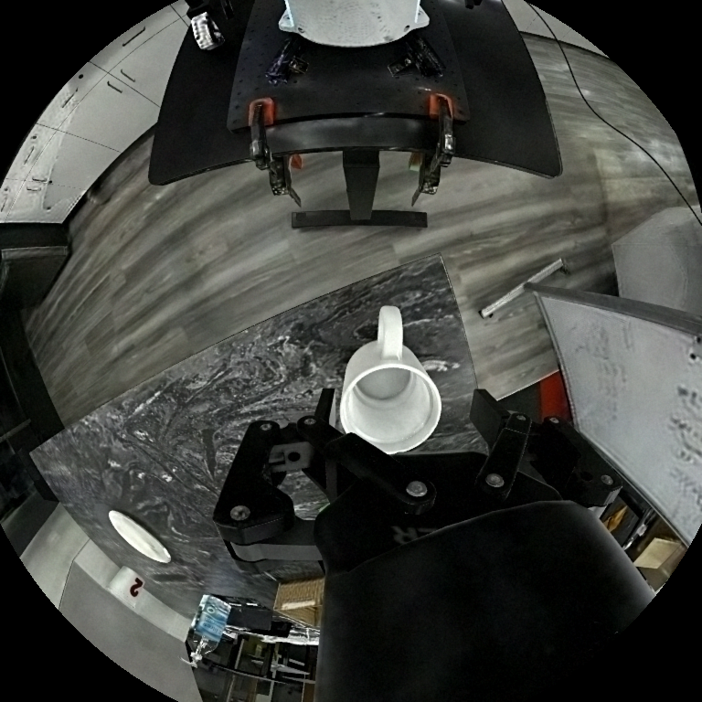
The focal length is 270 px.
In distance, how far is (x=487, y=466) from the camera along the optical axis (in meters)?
0.07

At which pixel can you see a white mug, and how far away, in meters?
[381, 398], 0.323 meters

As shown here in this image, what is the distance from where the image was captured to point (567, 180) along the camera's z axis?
1.02 metres

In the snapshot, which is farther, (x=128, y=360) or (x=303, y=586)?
(x=128, y=360)

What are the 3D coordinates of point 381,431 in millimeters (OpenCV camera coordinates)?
(31, 81, 259)

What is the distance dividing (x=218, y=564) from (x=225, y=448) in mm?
455

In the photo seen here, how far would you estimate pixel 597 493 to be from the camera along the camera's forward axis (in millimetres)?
56

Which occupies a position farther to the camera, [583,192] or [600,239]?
[600,239]

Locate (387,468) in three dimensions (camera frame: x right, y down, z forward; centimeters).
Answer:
(1.1, 3.6, 7.7)

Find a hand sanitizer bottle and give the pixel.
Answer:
(209, 611)

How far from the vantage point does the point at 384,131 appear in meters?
0.24

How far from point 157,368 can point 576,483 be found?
1867 mm

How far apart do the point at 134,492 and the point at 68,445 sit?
11.37 inches

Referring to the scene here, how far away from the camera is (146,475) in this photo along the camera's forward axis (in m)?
0.41

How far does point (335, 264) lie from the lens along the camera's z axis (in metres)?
1.23

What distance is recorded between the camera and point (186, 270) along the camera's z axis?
1237 millimetres

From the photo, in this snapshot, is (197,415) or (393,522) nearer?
(393,522)

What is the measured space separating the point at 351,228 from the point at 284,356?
1.03 meters

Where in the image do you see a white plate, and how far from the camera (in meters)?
(151, 549), 0.512 meters

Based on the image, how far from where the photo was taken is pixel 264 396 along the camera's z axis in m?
0.35
